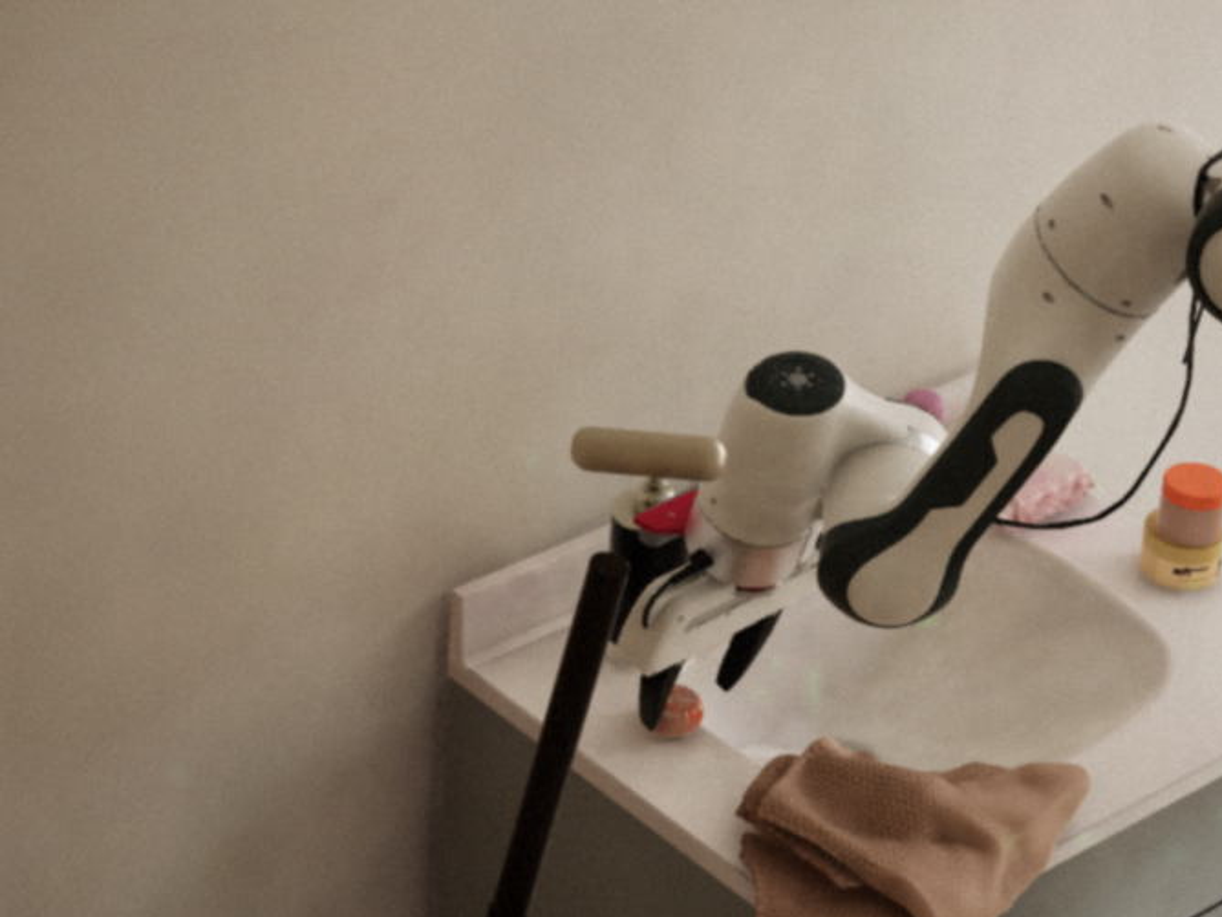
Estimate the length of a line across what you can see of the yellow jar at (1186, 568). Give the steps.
Actual size ≈ 6.8 cm
Opposite edges: (1137, 560), (1218, 574)
Size in pixels = sqrt((1218 - 1137)^2 + (574 - 560)^2) = 82 px
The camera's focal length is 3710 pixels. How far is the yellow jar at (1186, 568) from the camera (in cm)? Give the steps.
Distance from the camera = focal length * actual size / size in pixels = 3710 * 6.8 / 82 = 307.7 cm
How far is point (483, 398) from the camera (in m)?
2.86
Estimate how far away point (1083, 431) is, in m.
3.47
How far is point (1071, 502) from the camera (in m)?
3.21
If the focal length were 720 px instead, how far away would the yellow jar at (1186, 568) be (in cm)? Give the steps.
Distance from the camera = focal length * actual size / size in pixels = 720 * 6.8 / 82 = 59.7 cm
